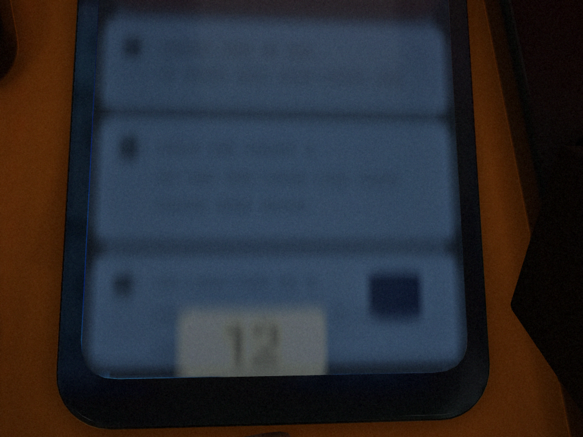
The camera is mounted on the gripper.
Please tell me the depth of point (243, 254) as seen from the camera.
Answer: 8.0 cm.
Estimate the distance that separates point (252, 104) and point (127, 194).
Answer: 2.6 cm.
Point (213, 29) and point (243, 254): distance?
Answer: 4.0 cm.
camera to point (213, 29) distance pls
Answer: 8.5 cm.
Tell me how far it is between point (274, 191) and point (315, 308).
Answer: 2.1 cm.
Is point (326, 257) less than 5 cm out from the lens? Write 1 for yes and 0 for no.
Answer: 0
